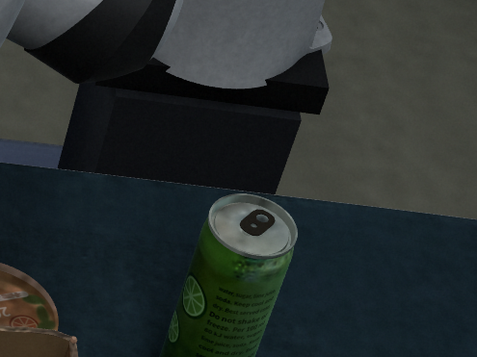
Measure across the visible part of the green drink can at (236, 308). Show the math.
True size ≈ 5.5 cm
Edges: (181, 290), (268, 319)
Apparent size = √((268 − 181)² + (319 − 290)²) = 92 px
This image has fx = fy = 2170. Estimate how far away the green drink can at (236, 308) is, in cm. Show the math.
Depth = focal length × true size ÷ apparent size = 2170 × 5.5 ÷ 92 = 129.7 cm
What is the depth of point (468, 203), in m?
2.771
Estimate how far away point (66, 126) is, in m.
2.740
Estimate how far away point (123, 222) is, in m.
1.478
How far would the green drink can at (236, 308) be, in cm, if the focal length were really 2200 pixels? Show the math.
Depth = focal length × true size ÷ apparent size = 2200 × 5.5 ÷ 92 = 131.5 cm
